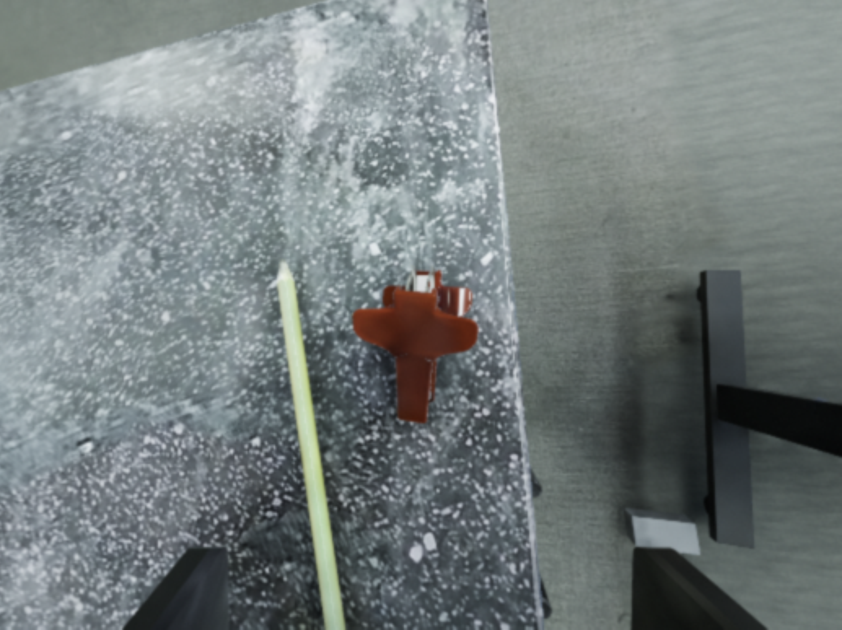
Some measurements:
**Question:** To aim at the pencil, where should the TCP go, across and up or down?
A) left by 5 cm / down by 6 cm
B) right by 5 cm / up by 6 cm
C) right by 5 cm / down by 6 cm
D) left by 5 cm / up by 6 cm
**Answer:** D

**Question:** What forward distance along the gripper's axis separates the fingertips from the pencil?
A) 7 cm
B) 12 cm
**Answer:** A

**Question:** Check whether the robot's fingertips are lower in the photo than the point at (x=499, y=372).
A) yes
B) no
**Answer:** A

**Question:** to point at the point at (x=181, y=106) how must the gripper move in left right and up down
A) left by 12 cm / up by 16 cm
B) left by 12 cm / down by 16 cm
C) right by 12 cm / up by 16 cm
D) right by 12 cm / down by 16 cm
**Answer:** A

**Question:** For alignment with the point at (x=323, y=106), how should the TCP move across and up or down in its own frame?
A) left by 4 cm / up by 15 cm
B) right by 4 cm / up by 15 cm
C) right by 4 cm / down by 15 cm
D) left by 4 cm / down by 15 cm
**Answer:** A

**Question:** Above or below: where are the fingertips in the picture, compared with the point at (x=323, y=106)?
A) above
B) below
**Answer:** B

